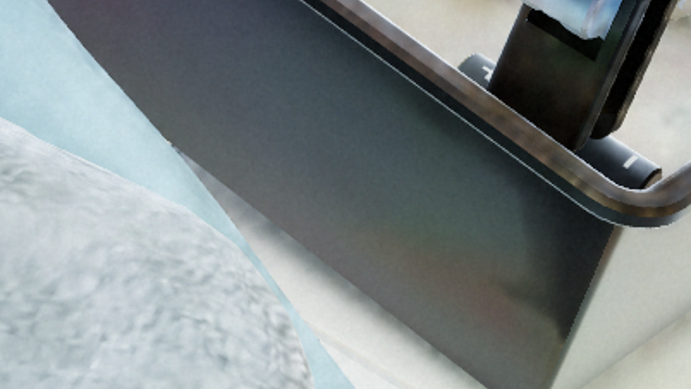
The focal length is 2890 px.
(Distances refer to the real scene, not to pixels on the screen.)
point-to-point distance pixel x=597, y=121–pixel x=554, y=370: 2 inches
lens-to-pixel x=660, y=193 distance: 21 inches
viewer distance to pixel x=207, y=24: 24 inches
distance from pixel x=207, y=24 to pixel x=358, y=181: 2 inches
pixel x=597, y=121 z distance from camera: 22 inches
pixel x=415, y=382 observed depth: 23 inches
